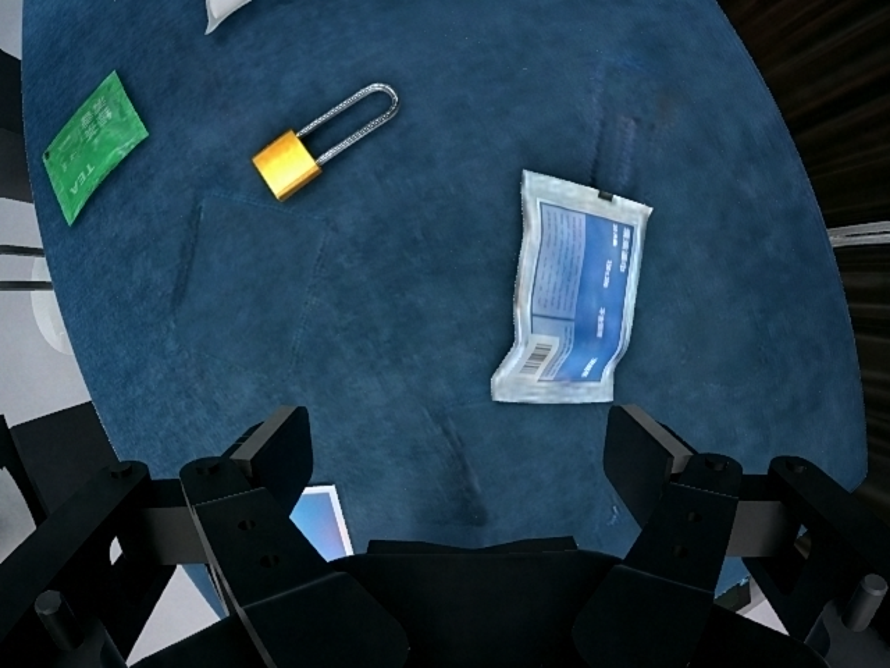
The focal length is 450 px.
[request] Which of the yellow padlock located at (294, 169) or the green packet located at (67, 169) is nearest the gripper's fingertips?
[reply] The yellow padlock.
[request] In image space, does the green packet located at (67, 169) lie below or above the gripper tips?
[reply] Above.
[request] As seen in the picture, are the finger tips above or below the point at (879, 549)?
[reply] Above.
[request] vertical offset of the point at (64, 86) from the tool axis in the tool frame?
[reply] Up: 22 cm.
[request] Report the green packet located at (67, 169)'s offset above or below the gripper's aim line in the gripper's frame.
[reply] Up: 13 cm.
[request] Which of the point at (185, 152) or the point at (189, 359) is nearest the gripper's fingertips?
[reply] The point at (189, 359).
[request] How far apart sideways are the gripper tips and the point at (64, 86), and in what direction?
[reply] Left: 34 cm.
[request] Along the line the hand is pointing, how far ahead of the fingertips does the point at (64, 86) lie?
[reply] Around 16 cm.
